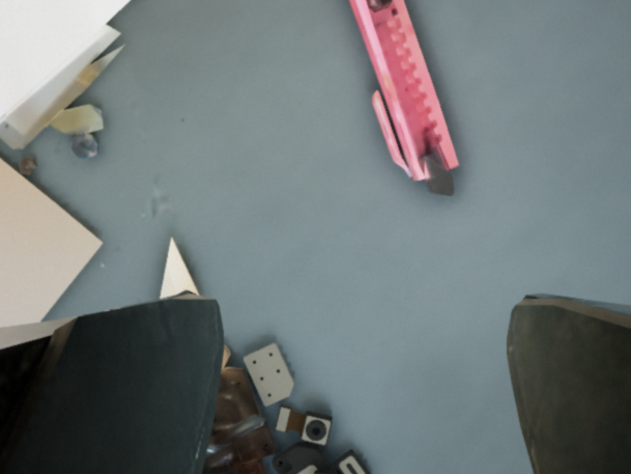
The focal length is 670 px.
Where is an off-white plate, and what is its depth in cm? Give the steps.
Position in the image: (280, 385)
Edge pixels: (259, 349), (281, 399)
Size in the image = √((281 - 259)² + (399 - 349)²) = 55 px
Actual size ≈ 1.8 cm
Depth = focal length × actual size / size in the image = 670 × 1.8 / 55 = 21.9 cm
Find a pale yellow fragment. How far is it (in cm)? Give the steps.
Position in the image: (85, 115)
Edge pixels: (48, 123), (102, 117)
Size in the image = √((102 - 48)² + (123 - 117)²) = 54 px
Actual size ≈ 1.8 cm
Depth = focal length × actual size / size in the image = 670 × 1.8 / 54 = 22.3 cm
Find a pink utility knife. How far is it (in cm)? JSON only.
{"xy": [402, 63], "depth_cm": 22.3}
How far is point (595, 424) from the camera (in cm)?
7.1
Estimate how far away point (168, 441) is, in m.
0.08
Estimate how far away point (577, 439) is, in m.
0.08
